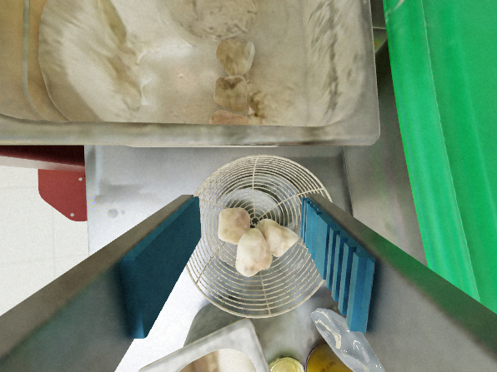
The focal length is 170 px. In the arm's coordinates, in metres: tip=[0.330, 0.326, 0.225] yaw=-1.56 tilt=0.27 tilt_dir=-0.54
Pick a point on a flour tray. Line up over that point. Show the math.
Flour tray: pixel (24, 120)
Where the gripper would land: (235, 195)
Offset right in the image ≈ -0.140 m
Offset up in the image ≈ 0.059 m
Image right, in the arm's axes = (cos(yaw), sin(yaw)) = (cos(-1.56), sin(-1.56)) = (0.011, -1.000)
Image up, in the arm's axes = (-sin(yaw), cos(yaw)) = (1.000, 0.011)
Move = offset right × image right + offset up × image up = -0.140 × (0.011, -1.000) + 0.059 × (1.000, 0.011) = (0.057, 0.141) m
New position = tip + move = (0.330, 0.326) + (0.057, 0.141) = (0.387, 0.467) m
Distance to move = √(0.057² + 0.141²) = 0.152 m
Lined up before the move (within 0.02 m)? 0.152 ≥ 0.02, so no
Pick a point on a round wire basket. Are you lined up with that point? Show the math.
Round wire basket: pixel (202, 292)
Where the gripper would land: (235, 195)
Offset right in the image ≈ -0.035 m
Offset up in the image ≈ -0.087 m
Image right, in the arm's axes = (cos(yaw), sin(yaw)) = (cos(-1.56), sin(-1.56)) = (0.011, -1.000)
Image up, in the arm's axes = (-sin(yaw), cos(yaw)) = (1.000, 0.011)
Move = offset right × image right + offset up × image up = -0.035 × (0.011, -1.000) + (-0.087) × (1.000, 0.011) = (-0.087, 0.034) m
New position = tip + move = (0.330, 0.326) + (-0.087, 0.034) = (0.243, 0.360) m
Distance to move = √((-0.087)² + 0.034²) = 0.093 m
Lined up (within 0.02 m)? 0.093 ≥ 0.02, so no
